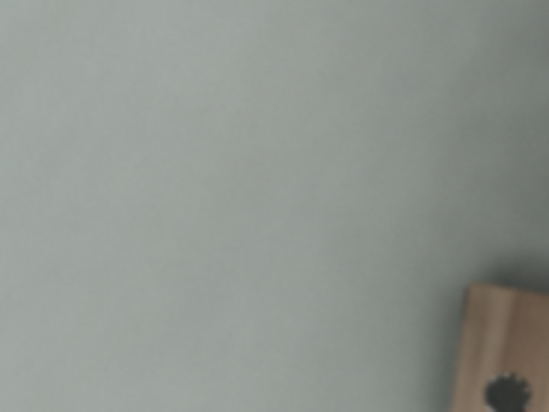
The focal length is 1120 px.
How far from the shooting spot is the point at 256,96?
0.652 feet

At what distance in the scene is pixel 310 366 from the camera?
18.9cm

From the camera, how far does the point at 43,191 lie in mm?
196

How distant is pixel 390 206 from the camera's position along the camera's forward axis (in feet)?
0.637

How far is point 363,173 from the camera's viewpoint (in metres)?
0.195

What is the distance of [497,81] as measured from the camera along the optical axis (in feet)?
0.651

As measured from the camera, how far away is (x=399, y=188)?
19.5 cm

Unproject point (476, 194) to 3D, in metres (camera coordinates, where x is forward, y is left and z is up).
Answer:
(0.194, -0.035, 0.002)

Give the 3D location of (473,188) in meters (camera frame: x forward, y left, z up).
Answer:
(0.194, -0.035, 0.003)

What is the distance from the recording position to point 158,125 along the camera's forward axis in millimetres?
198

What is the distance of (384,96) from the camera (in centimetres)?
19.8
